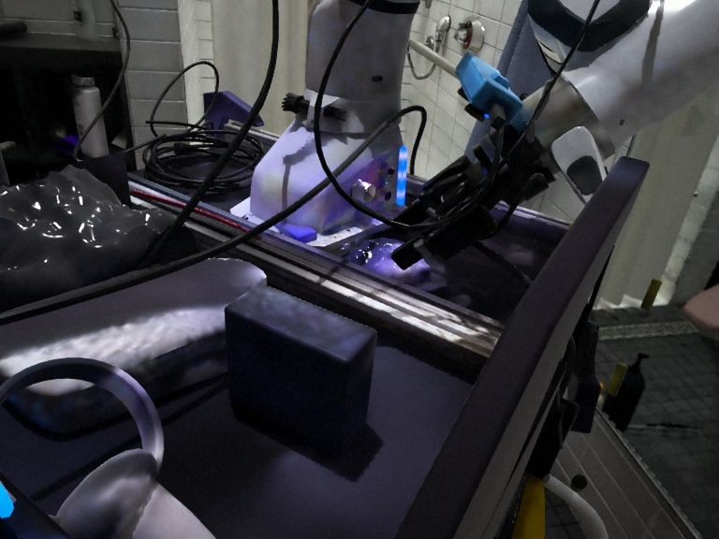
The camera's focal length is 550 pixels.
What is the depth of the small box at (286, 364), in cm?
37.4
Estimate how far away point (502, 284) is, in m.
0.58
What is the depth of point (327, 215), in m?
0.58
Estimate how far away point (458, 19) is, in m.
1.99
